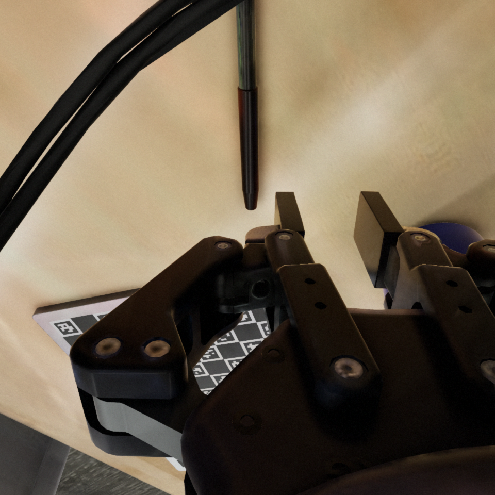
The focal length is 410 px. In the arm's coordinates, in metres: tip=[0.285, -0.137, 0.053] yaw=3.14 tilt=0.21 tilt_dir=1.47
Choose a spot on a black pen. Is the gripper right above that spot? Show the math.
Black pen: pixel (248, 7)
Where the gripper would land: (309, 139)
Error right in the image ≈ -0.033 m
Error up in the image ≈ 0.065 m
Image right, in the arm's axes = (cos(yaw), sin(yaw)) = (cos(3.14), sin(3.14)) = (-1.000, 0.002)
Image up, in the arm's axes = (-sin(yaw), cos(yaw)) = (-0.002, -1.000)
Move = error right × image right + error up × image up = -0.033 × (-1.000, 0.002) + 0.065 × (-0.002, -1.000) = (0.033, -0.065) m
New position = tip + move = (0.285, -0.137) + (0.033, -0.065) = (0.318, -0.202) m
Length of the move = √(0.033² + (-0.065)²) = 0.073 m
Lined up (within 0.02 m)? 0.073 ≥ 0.02, so no
